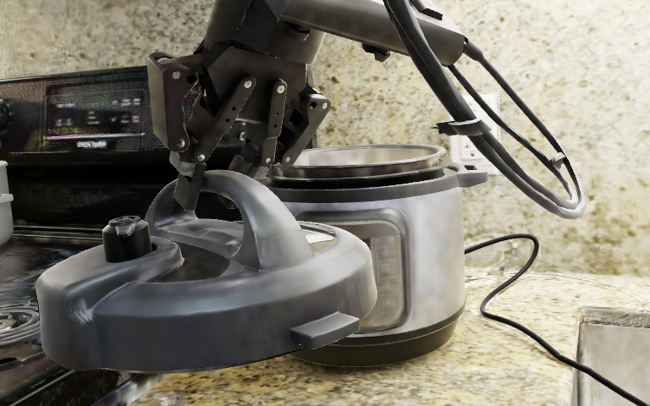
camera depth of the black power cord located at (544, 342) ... 25.1 inches
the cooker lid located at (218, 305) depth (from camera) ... 13.5 inches
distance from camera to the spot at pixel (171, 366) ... 13.5 inches
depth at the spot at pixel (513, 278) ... 32.8 inches
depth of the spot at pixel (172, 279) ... 14.6 inches
